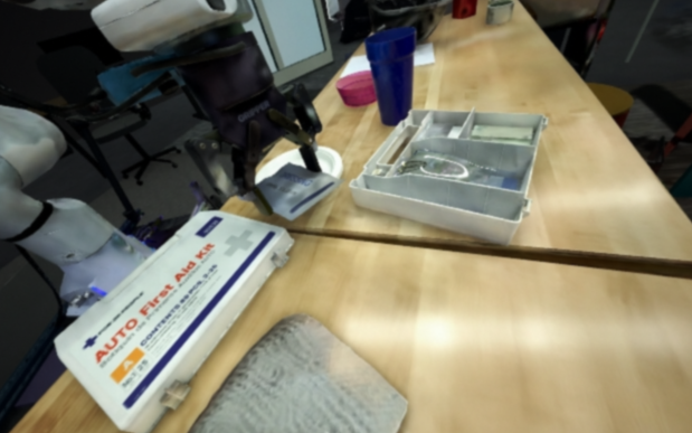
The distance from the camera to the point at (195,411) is 23.2 cm.
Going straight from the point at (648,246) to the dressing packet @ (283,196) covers 37.4 cm.
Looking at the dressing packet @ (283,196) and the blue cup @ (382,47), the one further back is the blue cup.
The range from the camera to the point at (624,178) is 30.8 cm.
